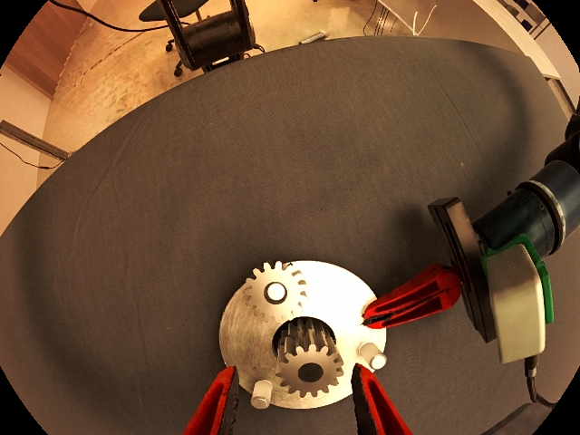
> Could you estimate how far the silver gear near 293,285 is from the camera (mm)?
139 mm
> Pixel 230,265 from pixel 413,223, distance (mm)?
161 mm
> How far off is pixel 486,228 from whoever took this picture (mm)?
106 mm
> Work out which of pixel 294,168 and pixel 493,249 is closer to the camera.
pixel 493,249
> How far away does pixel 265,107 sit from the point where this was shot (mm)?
193 mm
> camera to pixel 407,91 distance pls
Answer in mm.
197 mm
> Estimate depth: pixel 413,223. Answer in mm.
178 mm
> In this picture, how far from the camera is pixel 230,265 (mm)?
174 mm
